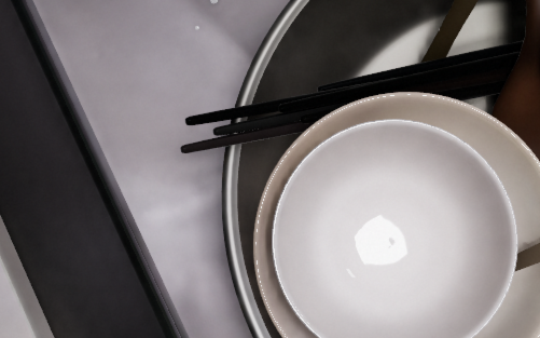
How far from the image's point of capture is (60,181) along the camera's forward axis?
423 mm

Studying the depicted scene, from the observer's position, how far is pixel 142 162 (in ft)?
1.624

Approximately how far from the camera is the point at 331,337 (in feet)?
1.326

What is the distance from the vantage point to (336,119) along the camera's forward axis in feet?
1.405

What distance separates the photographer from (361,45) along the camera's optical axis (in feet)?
1.582

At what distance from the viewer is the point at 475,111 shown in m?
0.421

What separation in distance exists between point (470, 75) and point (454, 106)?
1.43 inches

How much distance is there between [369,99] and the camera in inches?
16.75

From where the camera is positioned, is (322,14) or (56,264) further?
(322,14)

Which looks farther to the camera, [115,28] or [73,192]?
[115,28]

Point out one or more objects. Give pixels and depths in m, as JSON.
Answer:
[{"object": "black chopstick", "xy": [327, 98], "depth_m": 0.427}, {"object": "white bowl", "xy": [402, 195], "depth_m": 0.451}]

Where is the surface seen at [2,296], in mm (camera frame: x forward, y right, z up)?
(302, -91, -44)

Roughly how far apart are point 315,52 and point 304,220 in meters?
0.091

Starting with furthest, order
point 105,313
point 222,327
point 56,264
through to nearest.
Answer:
point 222,327, point 105,313, point 56,264

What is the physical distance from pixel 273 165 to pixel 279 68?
2.04 inches

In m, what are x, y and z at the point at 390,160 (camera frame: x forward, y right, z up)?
(0.439, 0.061, 0.004)

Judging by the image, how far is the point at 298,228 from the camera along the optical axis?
0.430 meters

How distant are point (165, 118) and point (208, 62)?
4.0 centimetres
